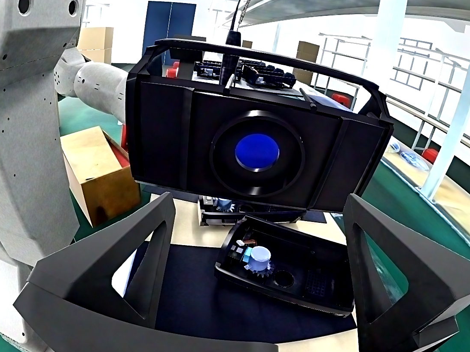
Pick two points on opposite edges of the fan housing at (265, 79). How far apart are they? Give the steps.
Real size: about 20.7 cm
Opposite edges: (245, 77), (295, 82)
Apparent size = sqrt((295 - 245)^2 + (82 - 77)^2) = 50 px
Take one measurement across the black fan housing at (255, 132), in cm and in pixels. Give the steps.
Real size: about 11.0 cm
Opposite edges: (244, 202), (268, 52)
Apparent size = sqrt((268 - 244)^2 + (202 - 52)^2) = 152 px
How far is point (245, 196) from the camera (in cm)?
17.3
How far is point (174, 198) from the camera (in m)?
0.450
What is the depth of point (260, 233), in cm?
34.9
